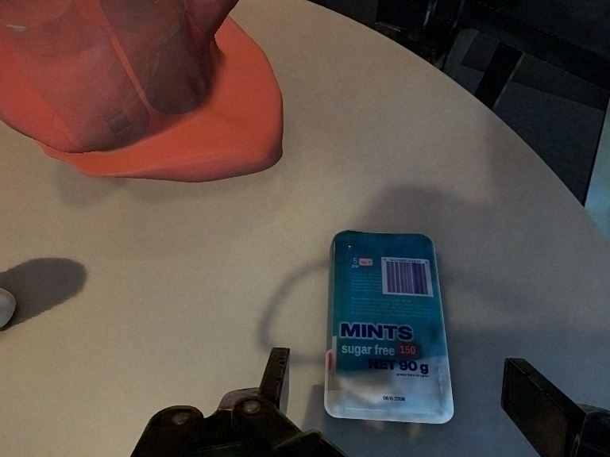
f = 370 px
[request] Is the gap between the camera and the spot at (462, 163) smaller than 50 centimeters?
[reply] yes
[request] What depth would a depth sensor at the camera report for the spot at (354, 78)? Tell me briefly.
[reply] Around 31.3 centimeters.
[request] Calculate the distance from the spot at (83, 214) to the spot at (87, 374). Answer in a sentence.
[reply] They're about 10.7 centimeters apart.
[request] What depth does the camera see the spot at (194, 259) at? Answer in a sentence.
[reply] I'd say 23.7 centimeters.
[request] Distance of the spot at (83, 214) from the lens? Tell me briefly.
[reply] 25.3 centimeters or so.
[request] The spot at (87, 374) is it farther from camera than the spot at (454, 94)?
[reply] no
[request] How far is it from the spot at (354, 78) over to the spot at (194, 259)? Tell me briefly.
[reply] Around 20.1 centimeters.
